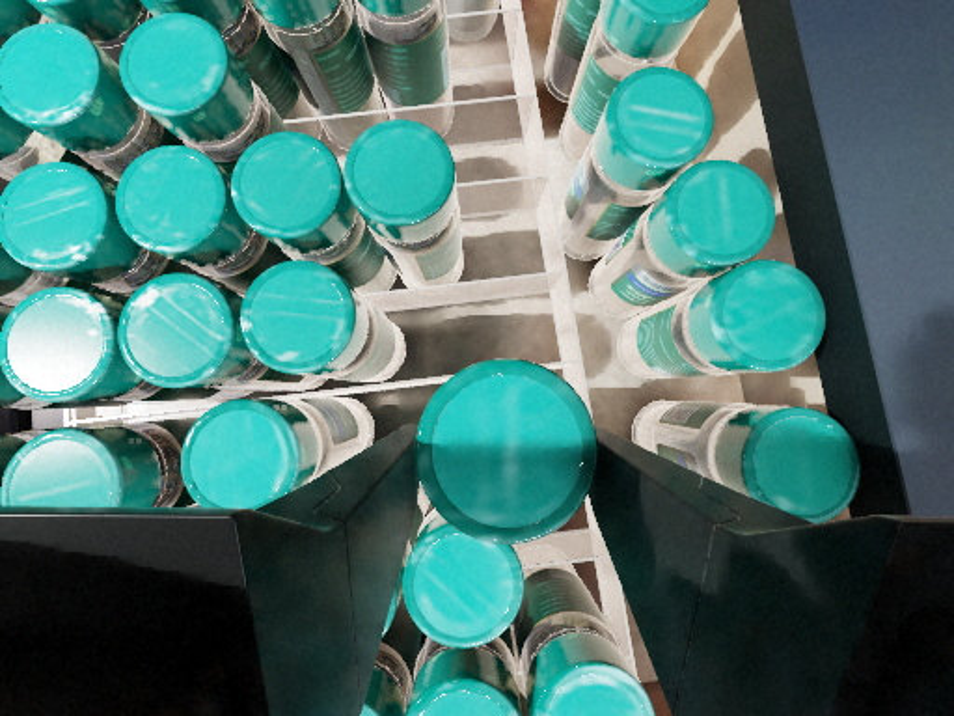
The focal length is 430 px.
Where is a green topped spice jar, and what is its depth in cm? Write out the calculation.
Position in the image: (500, 465)
Edge pixels: (506, 358), (506, 543)
Span in pixels = 543 - 358 = 185 px
True span ≈ 4.1 cm
Depth = focal length * true span / span in pixels = 430 * 4.1 / 185 = 9.5 cm
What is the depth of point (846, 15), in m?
0.148
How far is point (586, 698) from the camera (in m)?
0.141
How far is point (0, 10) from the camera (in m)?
0.171
